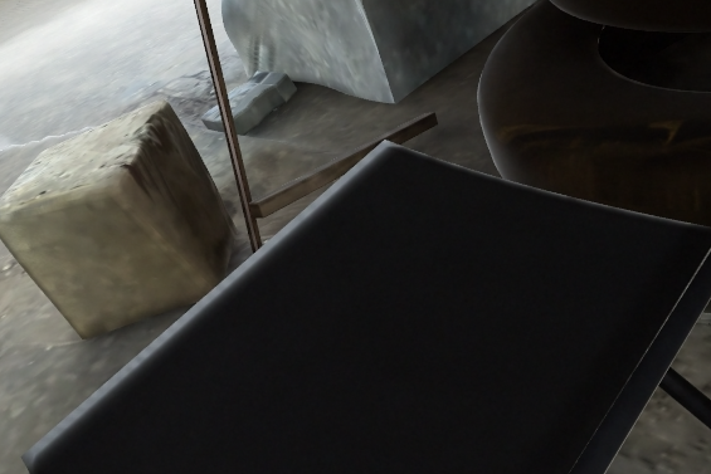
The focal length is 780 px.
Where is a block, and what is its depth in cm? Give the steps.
Position in the image: (150, 220)
Edge pixels: (25, 271), (213, 181)
Span in the image = sqrt((213 - 25)^2 + (271 - 181)^2) = 208 px
Physical span ≈ 21.1 cm
Depth = focal length * physical span / span in the image = 780 * 21.1 / 208 = 79.1 cm
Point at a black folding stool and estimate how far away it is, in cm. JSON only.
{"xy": [462, 445], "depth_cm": 27.1}
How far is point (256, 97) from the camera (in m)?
1.185
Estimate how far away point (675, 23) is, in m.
0.598
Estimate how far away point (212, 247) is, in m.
0.823
